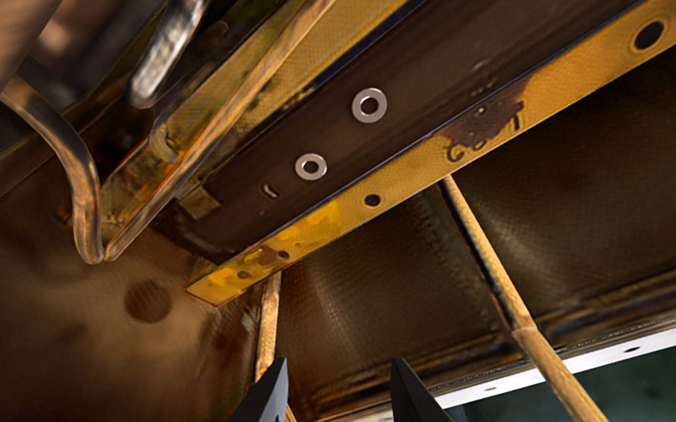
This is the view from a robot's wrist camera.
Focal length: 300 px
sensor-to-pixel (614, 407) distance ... 82.1 centimeters.
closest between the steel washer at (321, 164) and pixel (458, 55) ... Pixel (458, 55).
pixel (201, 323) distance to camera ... 33.2 centimeters.
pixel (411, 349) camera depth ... 25.1 centimeters.
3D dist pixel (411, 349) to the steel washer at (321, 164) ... 16.8 centimeters.
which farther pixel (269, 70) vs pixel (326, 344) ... Pixel (326, 344).
